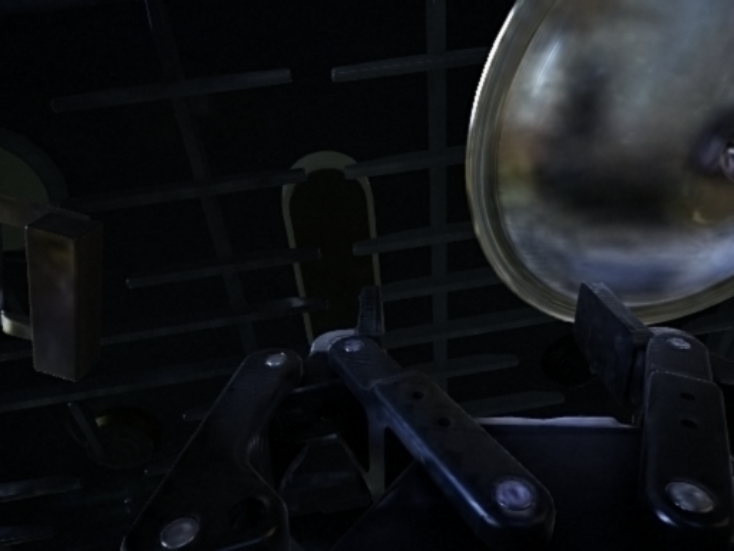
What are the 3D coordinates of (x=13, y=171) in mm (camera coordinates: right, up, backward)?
(-223, 65, -307)

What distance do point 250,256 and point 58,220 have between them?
0.468 feet

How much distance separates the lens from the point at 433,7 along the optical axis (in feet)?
0.890

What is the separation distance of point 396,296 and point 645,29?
0.712ft

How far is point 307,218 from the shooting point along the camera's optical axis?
0.352 metres

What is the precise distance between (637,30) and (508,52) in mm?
57

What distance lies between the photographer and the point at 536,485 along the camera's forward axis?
72mm

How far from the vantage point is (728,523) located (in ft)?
0.217

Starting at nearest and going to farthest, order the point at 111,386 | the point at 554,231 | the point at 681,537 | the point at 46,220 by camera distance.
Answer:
the point at 681,537 → the point at 46,220 → the point at 554,231 → the point at 111,386

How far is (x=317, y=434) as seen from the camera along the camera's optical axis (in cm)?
12.0

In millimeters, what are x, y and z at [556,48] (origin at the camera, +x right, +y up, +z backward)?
(92, 110, -235)

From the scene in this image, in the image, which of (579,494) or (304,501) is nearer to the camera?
(579,494)

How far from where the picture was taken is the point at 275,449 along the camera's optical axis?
0.119 metres

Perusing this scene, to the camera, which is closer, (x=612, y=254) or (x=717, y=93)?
(x=717, y=93)

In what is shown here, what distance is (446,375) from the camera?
41.2 cm

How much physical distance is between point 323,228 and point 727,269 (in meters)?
0.262

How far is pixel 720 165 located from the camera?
245 millimetres
